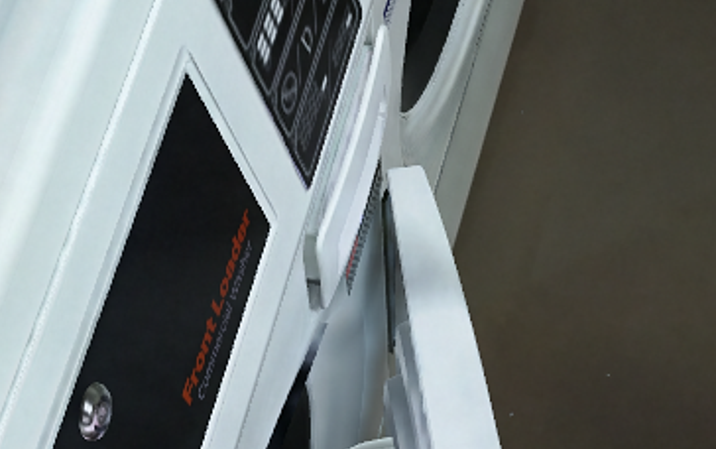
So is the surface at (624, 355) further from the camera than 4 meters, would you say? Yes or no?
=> no
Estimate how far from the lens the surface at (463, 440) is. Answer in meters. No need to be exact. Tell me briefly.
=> 0.9 meters from the camera.
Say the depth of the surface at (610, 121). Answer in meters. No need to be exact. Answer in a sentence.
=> The surface at (610, 121) sits about 1.9 meters away.
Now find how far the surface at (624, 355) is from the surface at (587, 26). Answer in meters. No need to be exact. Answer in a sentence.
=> I'd say 0.4 meters.
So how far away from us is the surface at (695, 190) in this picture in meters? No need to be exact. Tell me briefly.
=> Roughly 1.9 meters from the viewpoint.
